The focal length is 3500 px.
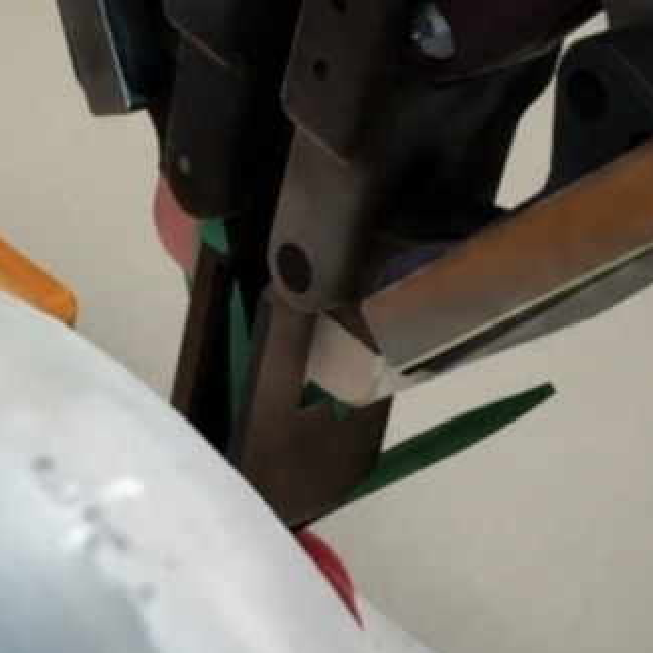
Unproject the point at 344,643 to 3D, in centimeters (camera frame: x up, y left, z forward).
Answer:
(-1.6, -0.1, 18.1)

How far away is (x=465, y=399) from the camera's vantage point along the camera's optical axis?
4.830ft

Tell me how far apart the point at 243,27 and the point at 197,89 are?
14 millimetres

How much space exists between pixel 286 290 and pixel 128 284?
1.09 m

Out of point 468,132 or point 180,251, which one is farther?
point 180,251

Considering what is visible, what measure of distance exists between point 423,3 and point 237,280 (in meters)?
0.06

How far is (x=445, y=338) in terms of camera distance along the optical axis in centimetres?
39.7

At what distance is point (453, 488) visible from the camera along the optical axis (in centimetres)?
142.5

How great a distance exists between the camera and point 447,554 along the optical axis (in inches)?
54.79

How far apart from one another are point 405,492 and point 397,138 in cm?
102.0

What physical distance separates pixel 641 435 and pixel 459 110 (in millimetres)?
1071

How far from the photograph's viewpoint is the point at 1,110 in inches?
62.58

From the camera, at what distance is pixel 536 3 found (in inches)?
14.88

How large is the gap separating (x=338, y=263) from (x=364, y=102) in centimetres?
2.5

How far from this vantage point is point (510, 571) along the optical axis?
1389mm

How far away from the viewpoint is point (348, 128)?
0.40 meters

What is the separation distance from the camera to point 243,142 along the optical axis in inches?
16.57

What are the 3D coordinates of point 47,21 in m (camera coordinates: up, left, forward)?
(0.144, 0.131, 1.652)

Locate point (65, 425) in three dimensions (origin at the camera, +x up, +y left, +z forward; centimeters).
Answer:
(-0.5, 1.4, 18.5)
